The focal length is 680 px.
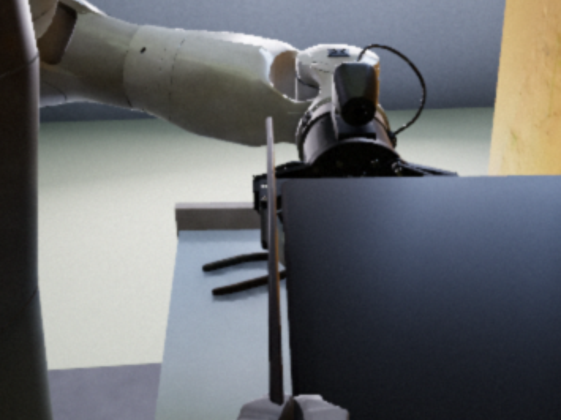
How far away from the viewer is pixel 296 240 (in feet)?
0.612

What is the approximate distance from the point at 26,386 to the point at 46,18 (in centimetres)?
32.8

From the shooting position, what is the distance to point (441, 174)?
48.2 cm

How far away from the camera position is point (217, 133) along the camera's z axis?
611mm

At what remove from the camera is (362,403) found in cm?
13.0

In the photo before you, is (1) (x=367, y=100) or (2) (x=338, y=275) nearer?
(2) (x=338, y=275)

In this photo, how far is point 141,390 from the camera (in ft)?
5.641

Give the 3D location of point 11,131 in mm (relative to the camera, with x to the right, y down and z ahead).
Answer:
(-115, -34, 295)

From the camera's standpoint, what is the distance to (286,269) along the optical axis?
0.176 m

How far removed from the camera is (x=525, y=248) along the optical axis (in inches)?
7.10

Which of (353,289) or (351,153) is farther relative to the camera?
(351,153)

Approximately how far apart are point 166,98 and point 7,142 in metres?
0.325

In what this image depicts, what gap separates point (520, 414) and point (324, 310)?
0.049 metres

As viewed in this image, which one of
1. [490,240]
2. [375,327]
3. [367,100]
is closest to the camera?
[375,327]

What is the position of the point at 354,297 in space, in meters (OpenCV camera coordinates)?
(0.018, 0.021, 0.162)

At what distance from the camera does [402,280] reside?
0.168 meters

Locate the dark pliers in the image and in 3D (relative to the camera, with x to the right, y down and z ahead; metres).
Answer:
[245, 256], at (-0.042, 0.056, 0.821)
